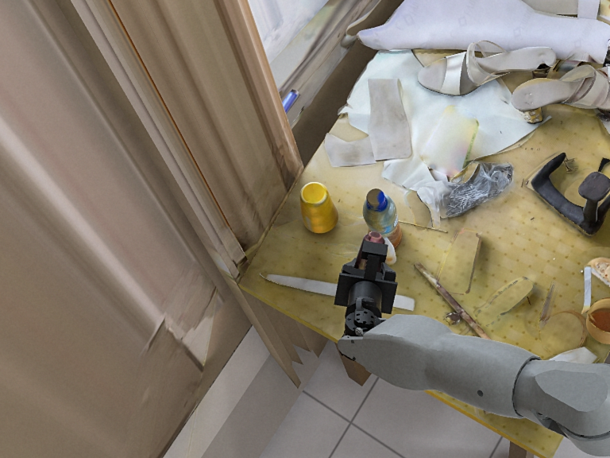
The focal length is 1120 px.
<question>Estimate the camera's range to the white sandal at (591, 83). In m, please. Reply in plain English.</question>
<answer>From where the picture was taken, the white sandal at (591, 83) is about 2.11 m away.</answer>
<question>Looking at this photo, what's the depth of the wooden stick at (429, 278) in m? Reply in plain English.</question>
<answer>Relative to the camera, the wooden stick at (429, 278) sits at a depth of 2.12 m.</answer>
<question>How far into the scene is pixel (384, 291), counting from the camera in m? Reply in plain English.</question>
<answer>The image puts pixel (384, 291) at a depth of 1.94 m.</answer>
